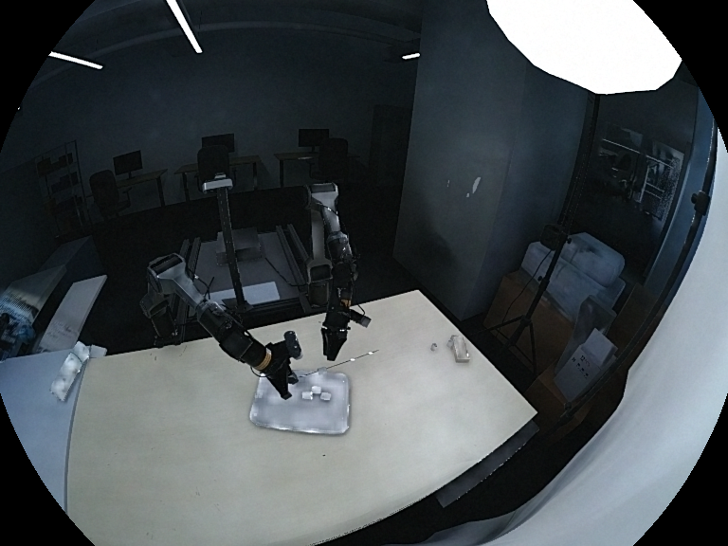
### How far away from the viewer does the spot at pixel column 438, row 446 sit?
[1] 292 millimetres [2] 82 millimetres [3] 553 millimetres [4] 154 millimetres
[3] 553 millimetres

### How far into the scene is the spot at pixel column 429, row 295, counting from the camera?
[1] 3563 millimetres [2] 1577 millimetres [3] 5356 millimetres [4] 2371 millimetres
[4] 2371 millimetres

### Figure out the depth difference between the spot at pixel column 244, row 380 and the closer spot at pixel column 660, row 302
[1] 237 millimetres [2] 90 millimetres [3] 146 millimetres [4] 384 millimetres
[4] 384 millimetres

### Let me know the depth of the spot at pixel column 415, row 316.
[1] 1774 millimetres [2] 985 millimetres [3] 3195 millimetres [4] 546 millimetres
[2] 985 millimetres

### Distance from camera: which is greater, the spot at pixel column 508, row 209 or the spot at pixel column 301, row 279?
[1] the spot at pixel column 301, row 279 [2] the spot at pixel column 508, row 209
[2] the spot at pixel column 508, row 209

